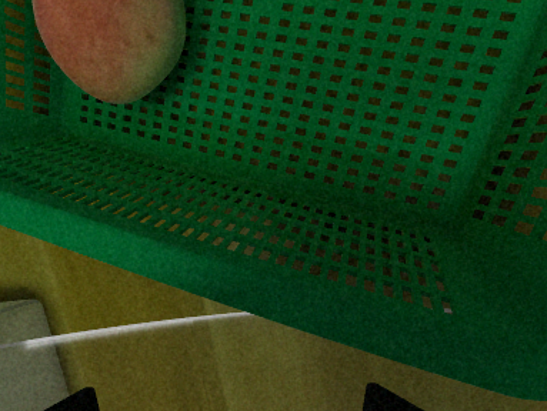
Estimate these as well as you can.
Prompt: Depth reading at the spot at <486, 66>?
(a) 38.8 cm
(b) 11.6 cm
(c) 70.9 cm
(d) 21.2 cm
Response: d

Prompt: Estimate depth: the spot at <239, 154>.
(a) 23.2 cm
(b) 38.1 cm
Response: a

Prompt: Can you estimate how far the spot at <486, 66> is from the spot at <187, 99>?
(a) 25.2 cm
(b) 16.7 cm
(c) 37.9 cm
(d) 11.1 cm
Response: b

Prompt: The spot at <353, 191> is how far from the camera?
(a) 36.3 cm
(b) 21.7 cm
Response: b

